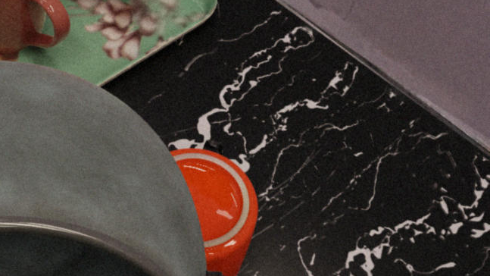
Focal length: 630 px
From the hand's current position, the terracotta mug at (4, 11) is to the left.
Moving straight along its axis, the tool tip reaches the level of the terracotta mug at (4, 11) after 34.8 centimetres.
